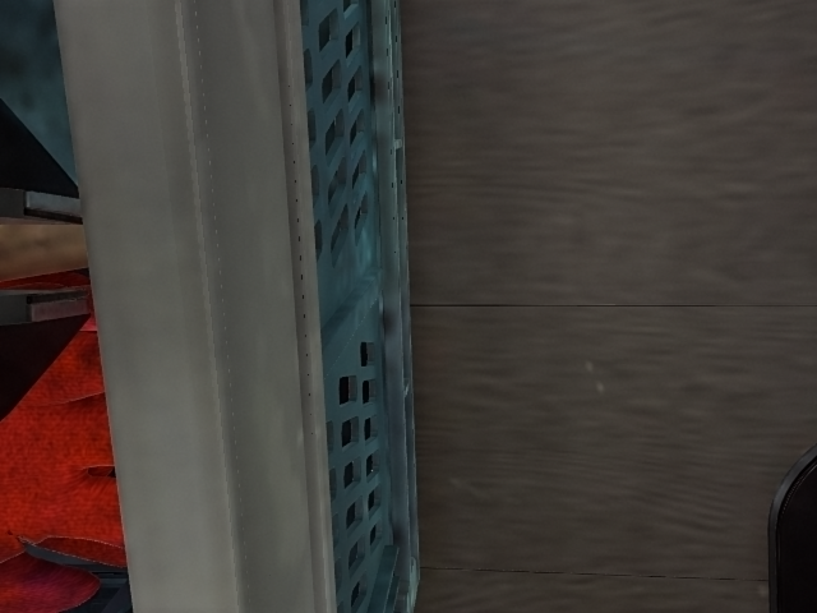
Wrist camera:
Query: How far does the surface at x=769, y=300 sit to either side of the jaws in centimetres?
Result: Probably 16.7 cm right.
Query: Compute the left/right, up/down and forward/back components of the move to the surface at x=589, y=212, in the hand frame. Answer in centimetres.
Result: 12.0 cm right, 1.2 cm up and 6.3 cm forward.
Query: What's the camera depth reading for the surface at x=769, y=300 in centimetres?
Result: The depth is 20.6 cm.
Query: In this image, is the surface at x=26, y=280 less than 15 cm from the tips of the fingers?
Result: yes
Query: Give the up/down error between the gripper's forward axis and the surface at x=769, y=300, measured in the wrist camera view. Answer in centimetres.
Result: Approximately 1.1 cm down.
